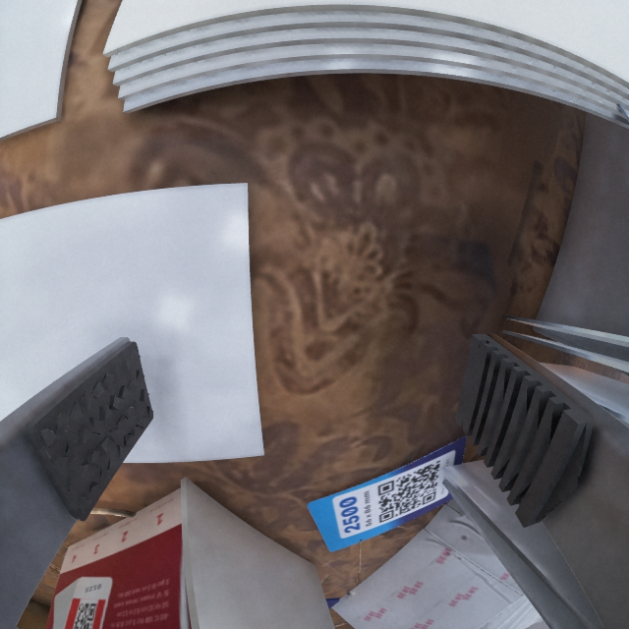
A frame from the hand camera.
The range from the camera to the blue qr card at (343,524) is 5.5 inches.
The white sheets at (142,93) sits 2.5 inches from the camera.
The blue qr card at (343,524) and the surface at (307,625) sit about 2.3 inches from each other.
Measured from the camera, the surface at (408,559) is 6.4 inches away.
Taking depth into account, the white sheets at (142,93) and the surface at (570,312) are 7.4 inches apart.
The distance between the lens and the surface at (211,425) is 4.1 inches.
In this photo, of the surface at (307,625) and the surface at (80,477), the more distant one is the surface at (307,625).
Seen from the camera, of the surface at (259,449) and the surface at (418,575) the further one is the surface at (418,575).
